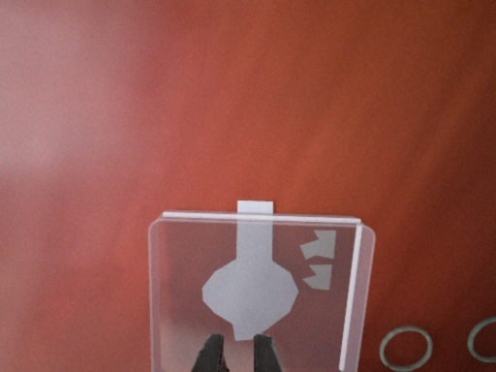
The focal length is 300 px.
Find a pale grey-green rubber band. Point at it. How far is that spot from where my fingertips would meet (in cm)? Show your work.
Where the fingertips would meet: at (239, 347), depth ≈ 9.4 cm
Pale grey-green rubber band: at (405, 327), depth ≈ 11.4 cm
Ahead = object depth − fingertip depth = 11.4 − 9.4 = 2.0 cm
Right of the fingertips ≈ 6.2 cm
Down from the fingertips ≈ 0.3 cm
Distance = √(ahead² + right² + down²) = √(2.0² + 6.2² + 0.3²) = 6.5 cm
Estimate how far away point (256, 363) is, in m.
0.08
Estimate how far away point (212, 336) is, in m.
0.09
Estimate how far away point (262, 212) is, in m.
0.10
